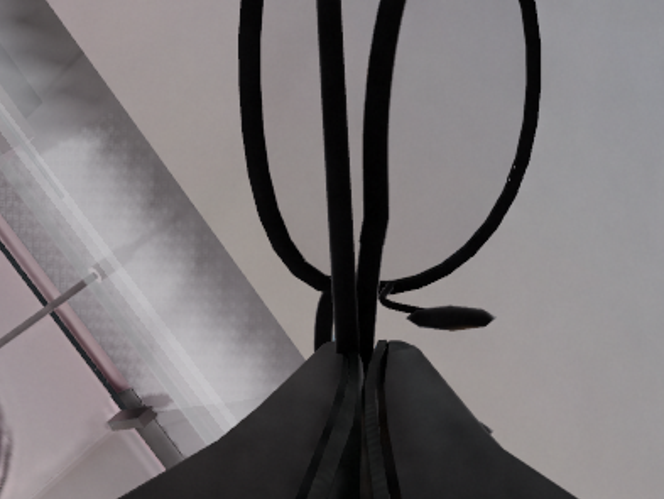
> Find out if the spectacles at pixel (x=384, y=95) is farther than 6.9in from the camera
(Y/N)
N
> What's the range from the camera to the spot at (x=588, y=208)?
around 8.6in
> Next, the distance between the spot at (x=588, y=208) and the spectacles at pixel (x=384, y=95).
around 5.2in
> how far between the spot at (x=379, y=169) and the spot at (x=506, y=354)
around 6.8in
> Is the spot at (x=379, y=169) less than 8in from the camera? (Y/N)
Y
